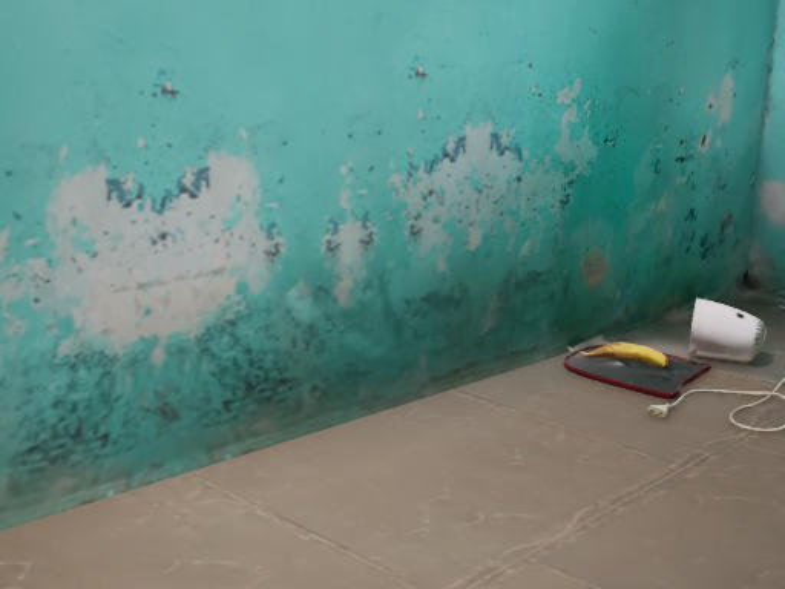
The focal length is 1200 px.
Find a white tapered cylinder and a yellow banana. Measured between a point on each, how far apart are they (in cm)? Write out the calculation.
White tapered cylinder: at (715, 327), depth: about 235.5 cm
Yellow banana: at (652, 356), depth: about 233.2 cm
Difference across the image: about 14.0 cm
Depth difference = 235.5 - 233.2 = 2.3 cm
Straight-line distance = sqrt(difference across the image^2 + depth difference^2) = sqrt(14.0^2 + 2.3^2) = 14.2 cm
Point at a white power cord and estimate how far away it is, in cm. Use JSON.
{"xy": [658, 408], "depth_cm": 208.7}
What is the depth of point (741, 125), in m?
2.735
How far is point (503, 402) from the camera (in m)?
2.150
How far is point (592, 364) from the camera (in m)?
2.340
